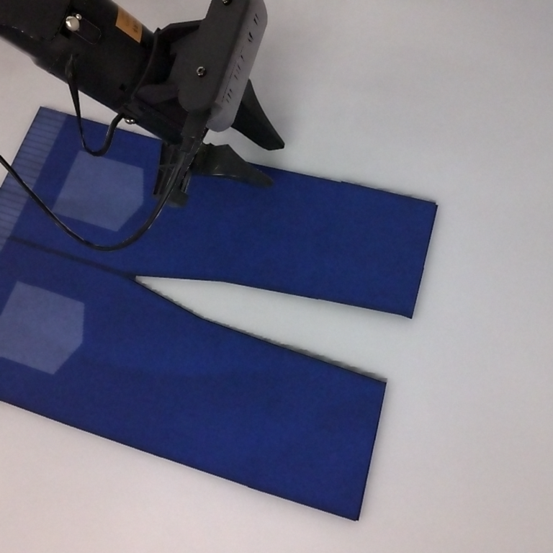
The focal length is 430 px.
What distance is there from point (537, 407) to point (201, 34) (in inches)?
14.80

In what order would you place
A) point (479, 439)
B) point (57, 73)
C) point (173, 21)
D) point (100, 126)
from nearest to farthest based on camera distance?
point (57, 73) < point (479, 439) < point (100, 126) < point (173, 21)

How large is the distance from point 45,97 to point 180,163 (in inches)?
11.93

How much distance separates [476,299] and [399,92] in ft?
0.714

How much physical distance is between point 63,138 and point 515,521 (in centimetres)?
52.8

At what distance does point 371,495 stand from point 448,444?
76 millimetres

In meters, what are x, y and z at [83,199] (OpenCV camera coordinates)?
(-0.185, -0.074, 0.416)

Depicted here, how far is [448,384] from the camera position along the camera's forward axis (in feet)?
1.208

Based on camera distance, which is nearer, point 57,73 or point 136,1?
point 57,73

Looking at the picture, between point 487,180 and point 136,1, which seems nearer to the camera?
point 487,180

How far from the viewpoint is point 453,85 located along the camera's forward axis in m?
0.434

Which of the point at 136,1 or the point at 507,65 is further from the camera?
the point at 136,1

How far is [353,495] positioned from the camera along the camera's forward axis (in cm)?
34.3

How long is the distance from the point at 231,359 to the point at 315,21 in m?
0.360

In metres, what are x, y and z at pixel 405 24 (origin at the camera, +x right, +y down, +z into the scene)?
(0.135, -0.262, 0.452)

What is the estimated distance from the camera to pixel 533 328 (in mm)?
376

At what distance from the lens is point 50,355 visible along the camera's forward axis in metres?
0.383

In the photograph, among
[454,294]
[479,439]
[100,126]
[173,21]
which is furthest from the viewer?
[173,21]

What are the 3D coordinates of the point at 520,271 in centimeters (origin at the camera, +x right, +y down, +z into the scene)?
(21.8, -0.4, 38.8)

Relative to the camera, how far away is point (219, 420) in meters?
0.363

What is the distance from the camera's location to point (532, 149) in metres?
0.414

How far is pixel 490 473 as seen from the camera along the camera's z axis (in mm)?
351

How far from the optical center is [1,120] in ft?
1.462
